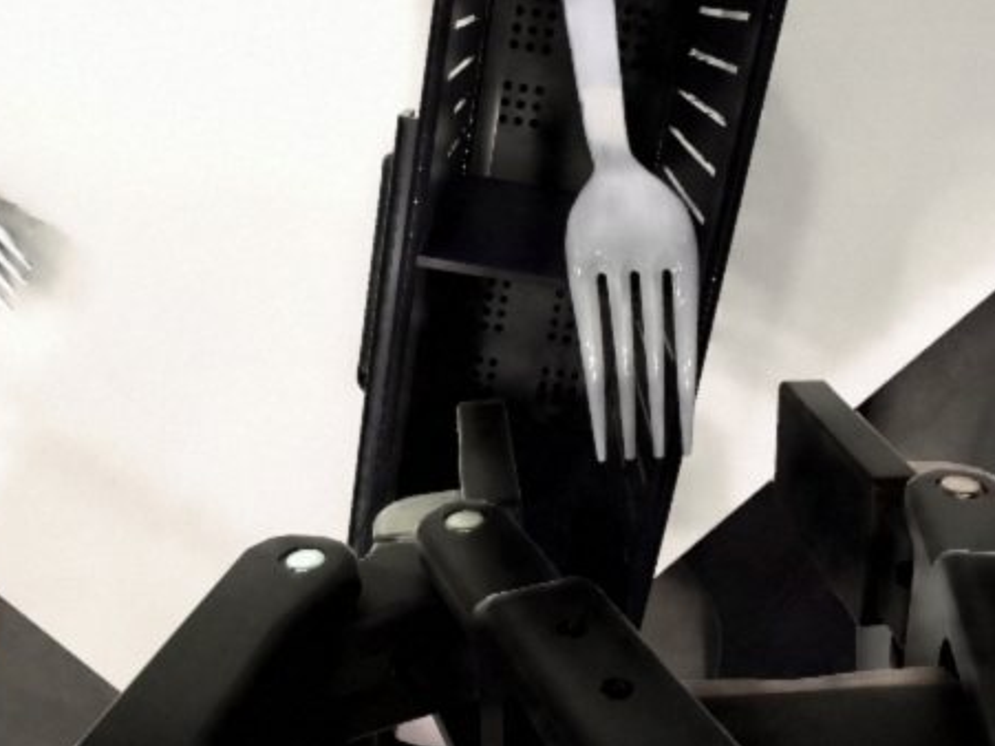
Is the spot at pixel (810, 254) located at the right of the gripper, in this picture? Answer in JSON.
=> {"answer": true}
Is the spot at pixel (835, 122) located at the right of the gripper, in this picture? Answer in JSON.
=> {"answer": true}
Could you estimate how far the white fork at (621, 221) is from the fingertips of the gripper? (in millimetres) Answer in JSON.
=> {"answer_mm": 49}
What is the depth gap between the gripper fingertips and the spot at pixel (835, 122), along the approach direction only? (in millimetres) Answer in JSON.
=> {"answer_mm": 138}
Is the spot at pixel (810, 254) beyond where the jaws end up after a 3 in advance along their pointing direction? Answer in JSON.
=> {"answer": true}
